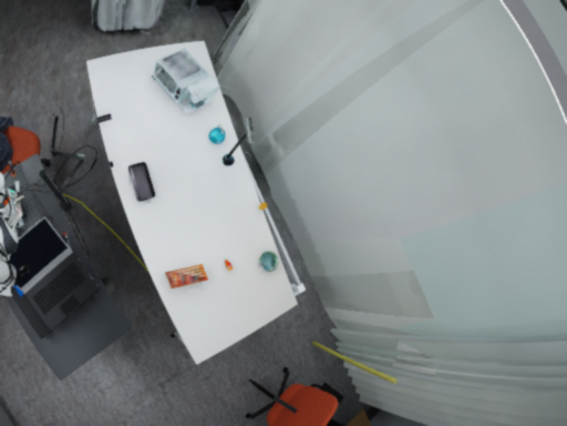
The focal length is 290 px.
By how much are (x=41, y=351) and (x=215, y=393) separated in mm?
1577

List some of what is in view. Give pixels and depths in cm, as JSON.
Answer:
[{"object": "green round container", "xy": [268, 259], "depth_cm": 190.4}]

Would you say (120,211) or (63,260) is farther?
(120,211)

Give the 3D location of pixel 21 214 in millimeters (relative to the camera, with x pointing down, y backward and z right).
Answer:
(9, -1147, -1463)

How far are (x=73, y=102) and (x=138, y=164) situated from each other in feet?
4.70

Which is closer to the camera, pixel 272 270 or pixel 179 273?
pixel 179 273

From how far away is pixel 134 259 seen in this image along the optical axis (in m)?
2.16

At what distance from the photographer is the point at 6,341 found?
1397mm

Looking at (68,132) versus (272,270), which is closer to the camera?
(272,270)

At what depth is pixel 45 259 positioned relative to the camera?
1.11 metres

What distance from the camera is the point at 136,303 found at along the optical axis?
2.08 metres

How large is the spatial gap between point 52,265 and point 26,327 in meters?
0.45

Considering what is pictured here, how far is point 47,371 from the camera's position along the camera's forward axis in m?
1.53

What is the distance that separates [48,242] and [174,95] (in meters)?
1.22

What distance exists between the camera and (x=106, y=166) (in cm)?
218.4

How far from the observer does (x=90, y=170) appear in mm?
2091

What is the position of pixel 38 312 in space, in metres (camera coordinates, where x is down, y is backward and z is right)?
(0.513, -1.054, -1.269)

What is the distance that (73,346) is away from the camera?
47.08 inches
